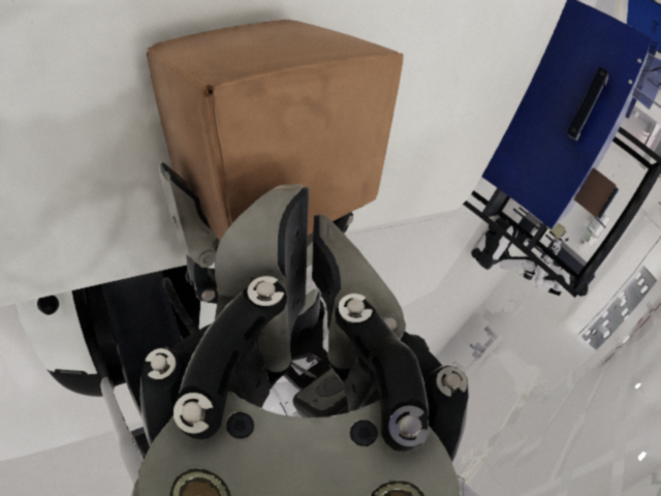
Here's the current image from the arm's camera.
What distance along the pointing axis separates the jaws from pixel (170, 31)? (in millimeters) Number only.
57

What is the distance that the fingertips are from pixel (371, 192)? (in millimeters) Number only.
44

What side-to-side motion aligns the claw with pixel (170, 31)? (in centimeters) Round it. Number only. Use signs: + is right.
-7

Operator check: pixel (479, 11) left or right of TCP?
right

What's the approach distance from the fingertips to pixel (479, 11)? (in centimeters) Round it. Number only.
24

